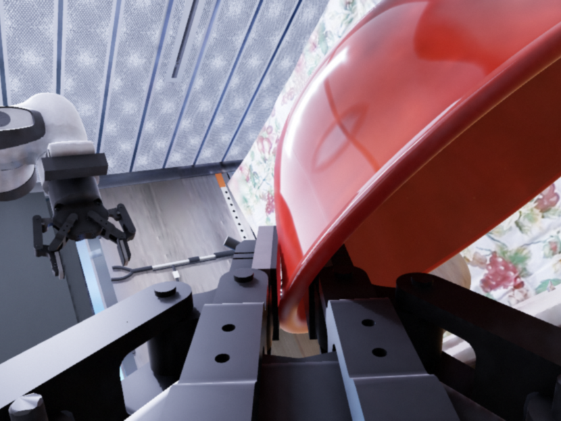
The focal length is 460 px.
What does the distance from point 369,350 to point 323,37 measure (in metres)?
1.278

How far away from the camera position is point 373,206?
90 millimetres

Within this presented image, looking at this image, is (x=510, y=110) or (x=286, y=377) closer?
(x=286, y=377)

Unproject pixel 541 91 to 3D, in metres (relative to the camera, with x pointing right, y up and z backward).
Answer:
(0.107, 0.049, -0.187)

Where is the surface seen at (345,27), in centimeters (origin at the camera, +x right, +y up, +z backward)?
(16.7, 46.6, -117.1)

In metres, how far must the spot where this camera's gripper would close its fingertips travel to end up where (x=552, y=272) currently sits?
0.856

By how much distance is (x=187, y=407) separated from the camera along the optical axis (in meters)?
0.062

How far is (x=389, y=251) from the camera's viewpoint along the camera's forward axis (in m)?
0.214

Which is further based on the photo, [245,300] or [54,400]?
[245,300]

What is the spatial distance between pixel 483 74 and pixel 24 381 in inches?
3.83

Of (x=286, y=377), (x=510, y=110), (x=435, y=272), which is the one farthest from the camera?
(x=435, y=272)

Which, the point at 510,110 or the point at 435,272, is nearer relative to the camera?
the point at 510,110

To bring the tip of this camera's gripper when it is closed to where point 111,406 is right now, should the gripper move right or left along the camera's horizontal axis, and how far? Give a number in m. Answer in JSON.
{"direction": "left", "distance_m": 0.037}

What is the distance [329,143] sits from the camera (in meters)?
0.109

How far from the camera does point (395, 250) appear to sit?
0.215m

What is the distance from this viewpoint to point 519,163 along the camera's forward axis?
0.677ft

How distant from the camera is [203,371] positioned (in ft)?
0.237

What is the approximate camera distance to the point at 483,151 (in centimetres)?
21.1

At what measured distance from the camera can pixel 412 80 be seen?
95 millimetres

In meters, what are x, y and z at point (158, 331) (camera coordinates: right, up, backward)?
(-0.026, -0.026, -0.100)

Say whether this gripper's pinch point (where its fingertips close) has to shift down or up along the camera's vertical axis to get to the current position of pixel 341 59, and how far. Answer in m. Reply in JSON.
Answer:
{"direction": "up", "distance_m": 0.055}

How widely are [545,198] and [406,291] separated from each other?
34.44 inches

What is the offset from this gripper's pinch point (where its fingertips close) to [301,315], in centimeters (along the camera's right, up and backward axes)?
(0.4, -1.9, -0.1)

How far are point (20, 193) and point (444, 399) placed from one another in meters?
0.898

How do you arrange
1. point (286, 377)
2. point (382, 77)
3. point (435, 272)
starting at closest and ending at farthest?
point (286, 377), point (382, 77), point (435, 272)

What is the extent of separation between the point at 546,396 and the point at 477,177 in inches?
5.85
